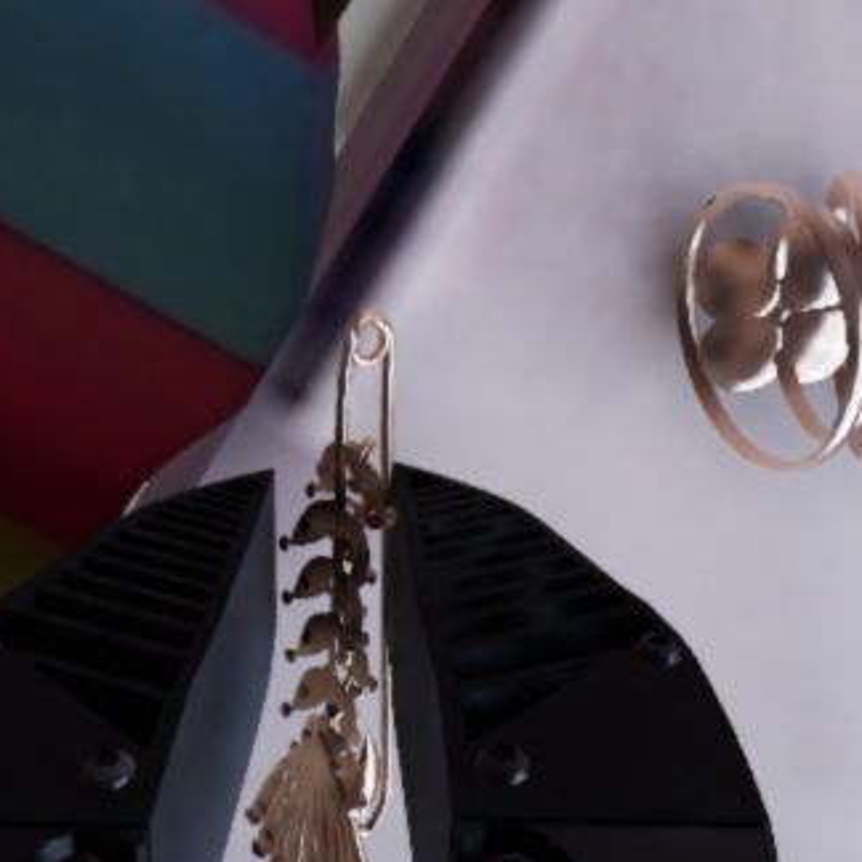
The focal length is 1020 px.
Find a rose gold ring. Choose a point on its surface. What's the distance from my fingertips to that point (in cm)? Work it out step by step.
Where the fingertips would meet: pixel (332, 565), depth: about 13.1 cm
Rose gold ring: pixel (772, 293), depth: about 15.9 cm
Forward = object depth - fingertip depth = 15.9 - 13.1 = 2.8 cm
Right of the fingertips: about 6.8 cm
Down from the fingertips: about -3.7 cm
Total distance = sqrt(forward^2 + right^2 + down^2) = sqrt(2.8^2 + 6.8^2 + (-3.7)^2) = 8.2 cm
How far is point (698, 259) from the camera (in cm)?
16.4
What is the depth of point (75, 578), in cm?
10.1
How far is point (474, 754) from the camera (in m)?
0.08
